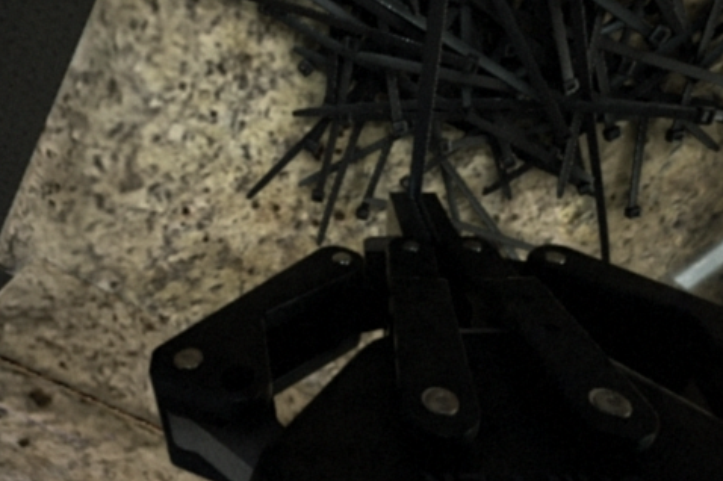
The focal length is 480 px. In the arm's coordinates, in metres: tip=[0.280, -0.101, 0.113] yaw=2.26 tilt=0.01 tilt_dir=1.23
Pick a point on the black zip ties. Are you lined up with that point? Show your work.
Black zip ties: pixel (493, 108)
Where the gripper would land: (378, 135)
Error right in the picture ≈ 0.051 m
Error up in the picture ≈ 0.018 m
Picture right, in the arm's axes = (cos(yaw), sin(yaw)) = (cos(2.26), sin(2.26)) = (-0.636, 0.772)
Picture up, in the arm's axes = (-sin(yaw), cos(yaw)) = (-0.772, -0.636)
Move = error right × picture right + error up × picture up = 0.051 × (-0.636, 0.772) + 0.018 × (-0.772, -0.636) = (-0.046, 0.028) m
Target = tip + move = (0.280, -0.101) + (-0.046, 0.028) = (0.234, -0.073) m
Distance to move = √((-0.046)² + 0.028²) = 0.054 m
Lined up (within 0.02 m)? 0.054 ≥ 0.02, so no
